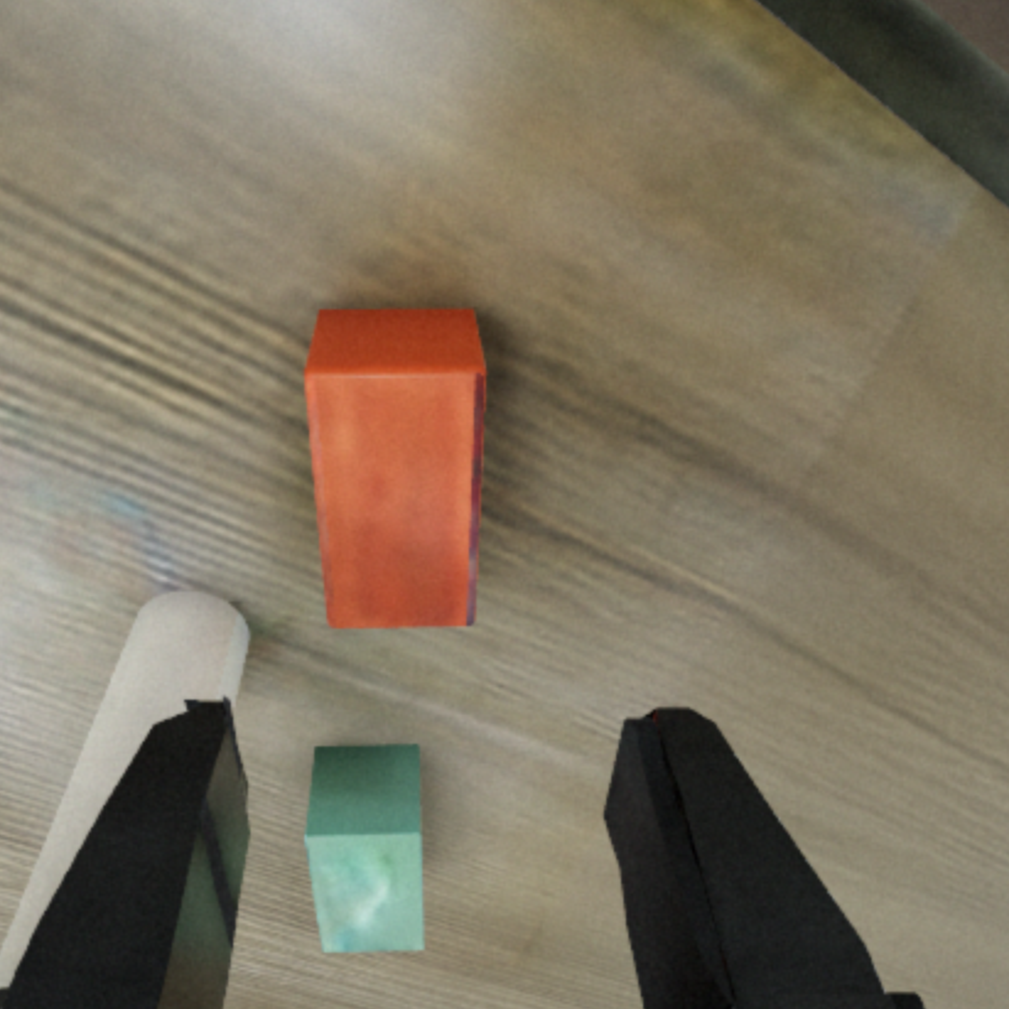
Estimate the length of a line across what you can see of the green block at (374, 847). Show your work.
Physical span ≈ 3.0 cm
Endpoints: (306, 849), (421, 847)
Span in pixels = √((421 − 306)² + (849 − 847)²) = 115 px
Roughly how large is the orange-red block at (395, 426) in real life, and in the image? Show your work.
Physical span ≈ 6.4 cm
Endpoints: (395, 309), (395, 627)
Span in pixels = 627 − 309 = 318 px
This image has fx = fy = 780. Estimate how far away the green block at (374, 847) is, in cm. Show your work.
Depth = focal length × physical span / span in pixels = 780 × 3.0 / 115 = 20.3 cm
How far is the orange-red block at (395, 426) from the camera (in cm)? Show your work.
Depth = focal length × physical span / span in pixels = 780 × 6.4 / 318 = 15.7 cm
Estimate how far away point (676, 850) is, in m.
0.084
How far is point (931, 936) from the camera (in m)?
0.290
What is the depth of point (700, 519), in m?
0.185
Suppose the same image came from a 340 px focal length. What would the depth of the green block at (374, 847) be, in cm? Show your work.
Depth = focal length × physical span / span in pixels = 340 × 3.0 / 115 = 8.9 cm
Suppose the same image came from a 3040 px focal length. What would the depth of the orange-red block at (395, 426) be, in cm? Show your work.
Depth = focal length × physical span / span in pixels = 3040 × 6.4 / 318 = 61.2 cm
